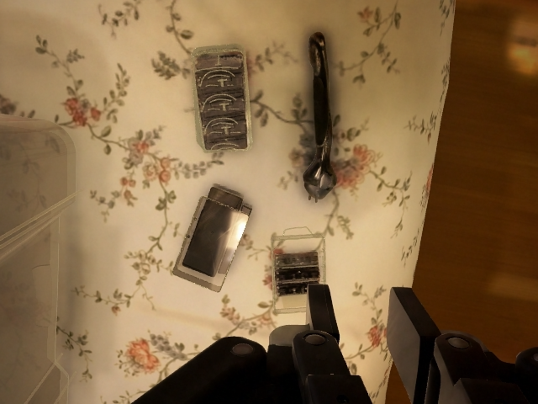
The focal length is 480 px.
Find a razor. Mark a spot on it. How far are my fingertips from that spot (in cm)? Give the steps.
Where the fingertips would meet: pixel (355, 313), depth ≈ 16.7 cm
Razor: pixel (324, 177), depth ≈ 38.3 cm
Ahead = object depth - fingertip depth = 38.3 - 16.7 = 21.6 cm
Right of the fingertips ≈ 1.4 cm
Down from the fingertips ≈ -5.9 cm
Distance = √(ahead² + right² + down²) = √(21.6² + 1.4² + (-5.9)²) = 22.4 cm
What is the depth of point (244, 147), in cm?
38.9
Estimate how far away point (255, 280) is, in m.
0.412
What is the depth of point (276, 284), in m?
0.405
